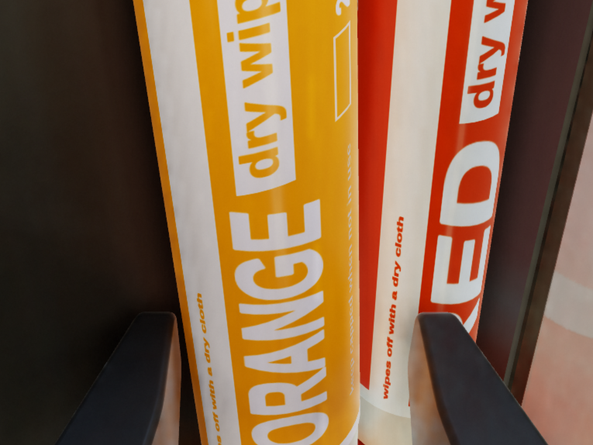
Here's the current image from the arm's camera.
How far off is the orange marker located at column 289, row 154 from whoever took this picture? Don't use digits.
eighty-two millimetres
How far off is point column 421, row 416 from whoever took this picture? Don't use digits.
ninety-eight millimetres
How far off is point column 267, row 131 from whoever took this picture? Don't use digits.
eighty millimetres
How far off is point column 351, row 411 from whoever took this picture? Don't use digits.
one hundred eight millimetres
